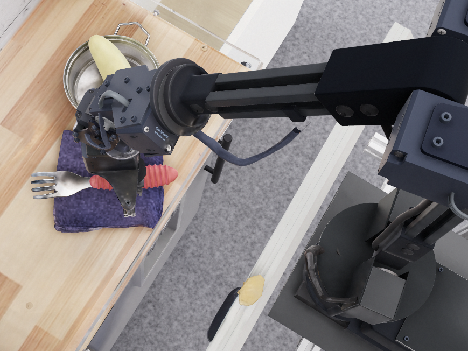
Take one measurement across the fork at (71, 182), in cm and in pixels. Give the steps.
Actual span ≈ 2.2 cm
Opposite edges: (71, 172), (72, 194)
Span in the image = √((72 - 71)² + (194 - 172)²) = 22 px
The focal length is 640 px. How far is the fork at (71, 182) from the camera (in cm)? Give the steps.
Distance = focal length · actual span / span in the image = 640 · 2.2 / 22 = 64.0 cm
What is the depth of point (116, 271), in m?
0.64
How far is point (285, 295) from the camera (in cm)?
63.9
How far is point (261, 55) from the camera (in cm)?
117.6
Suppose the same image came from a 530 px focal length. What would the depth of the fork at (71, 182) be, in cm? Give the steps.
Distance = focal length · actual span / span in the image = 530 · 2.2 / 22 = 53.0 cm
